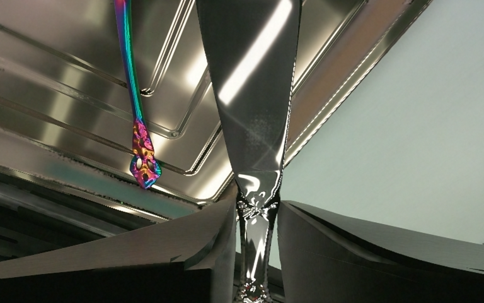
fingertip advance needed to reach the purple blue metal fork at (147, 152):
8.2cm.
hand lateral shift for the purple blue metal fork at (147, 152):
Left 6.5cm.
